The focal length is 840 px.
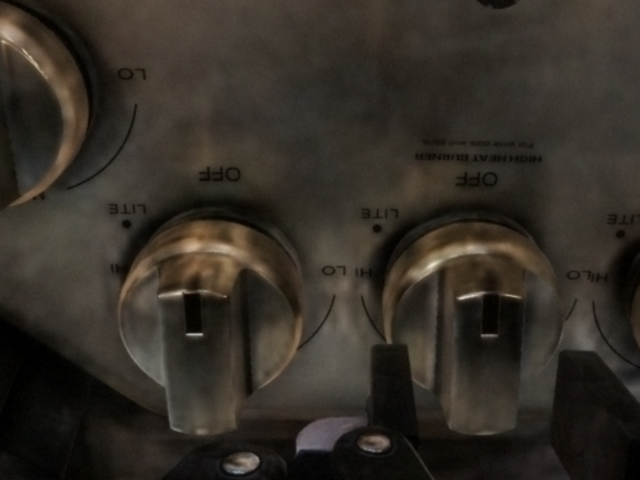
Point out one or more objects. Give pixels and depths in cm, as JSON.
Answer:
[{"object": "stove knob", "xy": [505, 310], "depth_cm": 17.2}]

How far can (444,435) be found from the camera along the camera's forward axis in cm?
28.5

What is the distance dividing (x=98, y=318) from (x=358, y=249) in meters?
0.070

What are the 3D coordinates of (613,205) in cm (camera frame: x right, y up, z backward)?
(7.2, 0.8, -20.4)

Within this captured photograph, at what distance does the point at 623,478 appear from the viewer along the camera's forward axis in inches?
5.20

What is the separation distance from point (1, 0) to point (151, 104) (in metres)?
0.037

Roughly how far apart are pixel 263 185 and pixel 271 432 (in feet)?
0.373

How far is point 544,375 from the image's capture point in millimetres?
227

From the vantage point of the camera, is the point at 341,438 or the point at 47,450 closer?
the point at 341,438

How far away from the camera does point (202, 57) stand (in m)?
0.190

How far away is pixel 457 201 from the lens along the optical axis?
0.204m

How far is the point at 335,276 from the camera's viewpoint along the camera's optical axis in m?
0.214

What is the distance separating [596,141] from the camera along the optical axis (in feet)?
0.645

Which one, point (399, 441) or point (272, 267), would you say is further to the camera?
point (272, 267)

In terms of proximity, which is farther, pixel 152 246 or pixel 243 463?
pixel 152 246

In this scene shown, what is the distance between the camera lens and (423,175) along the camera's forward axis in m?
0.201

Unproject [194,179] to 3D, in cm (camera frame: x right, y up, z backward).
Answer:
(-3.0, 1.5, -20.3)

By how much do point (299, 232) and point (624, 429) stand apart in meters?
0.099
